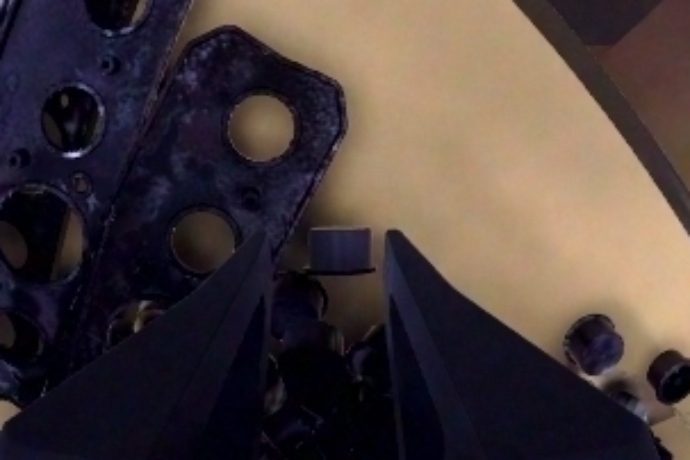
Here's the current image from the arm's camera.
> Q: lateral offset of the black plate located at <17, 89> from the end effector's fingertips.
8.8 cm left
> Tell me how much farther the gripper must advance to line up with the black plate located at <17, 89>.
3.1 cm
